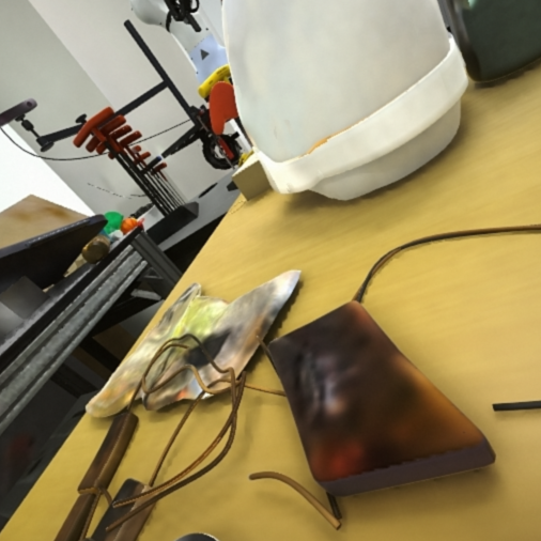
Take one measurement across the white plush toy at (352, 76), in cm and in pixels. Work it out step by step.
Actual size ≈ 17.6 cm
Edge pixels: (230, 76), (467, 76)
Size in pixels = 467 − 230 = 237 px
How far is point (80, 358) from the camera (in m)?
1.300
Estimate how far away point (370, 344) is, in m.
0.132
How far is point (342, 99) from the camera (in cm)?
22.0
